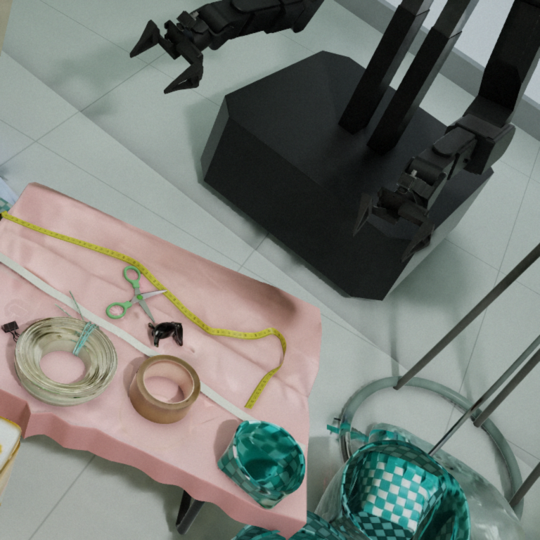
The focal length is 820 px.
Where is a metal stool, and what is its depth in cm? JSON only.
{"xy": [351, 407], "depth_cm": 177.4}
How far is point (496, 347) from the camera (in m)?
2.13
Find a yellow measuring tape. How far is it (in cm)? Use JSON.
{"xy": [179, 304], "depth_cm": 140.9}
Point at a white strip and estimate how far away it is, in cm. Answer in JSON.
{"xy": [20, 269], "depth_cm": 133.3}
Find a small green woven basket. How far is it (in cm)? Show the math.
Location: (269, 461)
Edge pixels: (234, 433), (296, 489)
Span in pixels = √((296 - 234)² + (489 - 433)²) = 84 px
Physical span ≈ 12.0 cm
Depth = focal length · physical span / span in pixels = 820 · 12.0 / 84 = 117.1 cm
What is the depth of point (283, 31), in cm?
291.9
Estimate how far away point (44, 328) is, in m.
1.23
